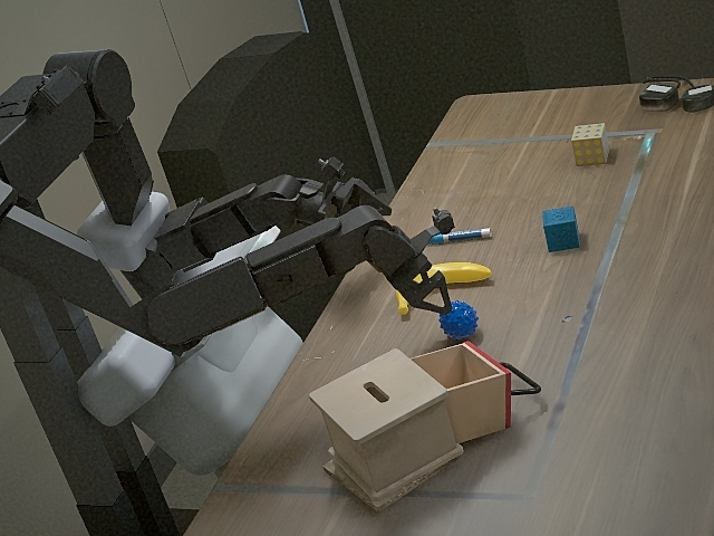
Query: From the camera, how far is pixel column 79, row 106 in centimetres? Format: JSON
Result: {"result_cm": 230}
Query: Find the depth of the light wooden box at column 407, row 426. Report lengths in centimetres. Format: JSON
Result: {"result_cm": 194}
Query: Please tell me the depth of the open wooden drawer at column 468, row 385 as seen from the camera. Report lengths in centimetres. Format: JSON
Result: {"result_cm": 197}
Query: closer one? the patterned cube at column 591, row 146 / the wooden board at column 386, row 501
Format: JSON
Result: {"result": "wooden board"}
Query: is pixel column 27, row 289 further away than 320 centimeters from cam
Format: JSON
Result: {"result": false}
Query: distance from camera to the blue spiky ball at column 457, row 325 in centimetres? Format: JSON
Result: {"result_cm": 223}
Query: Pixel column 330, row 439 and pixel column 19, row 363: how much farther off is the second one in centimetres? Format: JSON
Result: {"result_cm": 39}
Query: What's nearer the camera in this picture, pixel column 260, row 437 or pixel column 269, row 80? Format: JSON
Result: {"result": "pixel column 260, row 437"}
